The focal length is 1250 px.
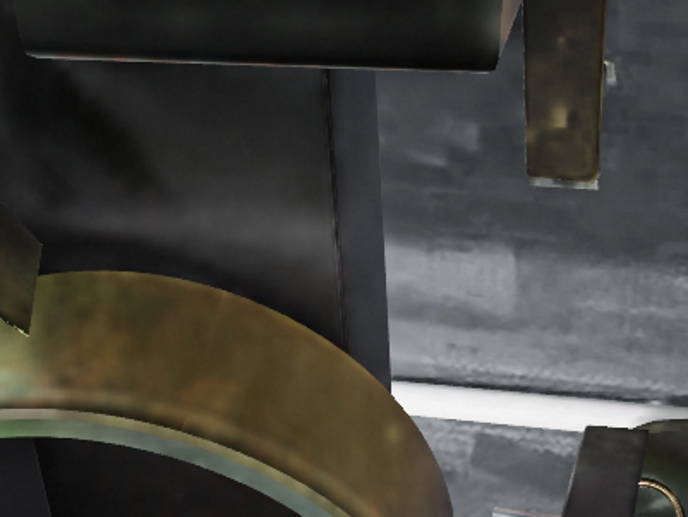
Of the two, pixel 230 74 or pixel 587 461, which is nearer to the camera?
pixel 230 74

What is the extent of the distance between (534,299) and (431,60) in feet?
3.52

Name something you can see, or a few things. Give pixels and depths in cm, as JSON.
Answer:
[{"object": "hollow ring", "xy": [354, 464], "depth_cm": 12.7}]

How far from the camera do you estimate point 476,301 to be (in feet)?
3.78

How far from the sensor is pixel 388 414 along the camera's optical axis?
0.458 feet

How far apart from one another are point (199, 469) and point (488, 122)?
0.92 m

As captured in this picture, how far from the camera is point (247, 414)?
122 mm

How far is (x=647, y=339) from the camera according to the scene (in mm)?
1116

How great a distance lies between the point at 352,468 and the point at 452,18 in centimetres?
6.5

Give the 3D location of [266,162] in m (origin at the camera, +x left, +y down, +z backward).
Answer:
(0.008, -0.010, -0.132)

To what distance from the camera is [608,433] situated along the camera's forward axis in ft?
1.28

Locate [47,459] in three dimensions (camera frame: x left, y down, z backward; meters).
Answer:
(0.039, 0.026, -0.165)

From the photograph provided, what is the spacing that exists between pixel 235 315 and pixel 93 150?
24mm

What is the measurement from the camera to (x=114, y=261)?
0.474 ft

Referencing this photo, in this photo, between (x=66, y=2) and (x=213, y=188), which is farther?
(x=213, y=188)

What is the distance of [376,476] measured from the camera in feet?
0.42

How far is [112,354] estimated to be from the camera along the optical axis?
0.12 m

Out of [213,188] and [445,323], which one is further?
[445,323]
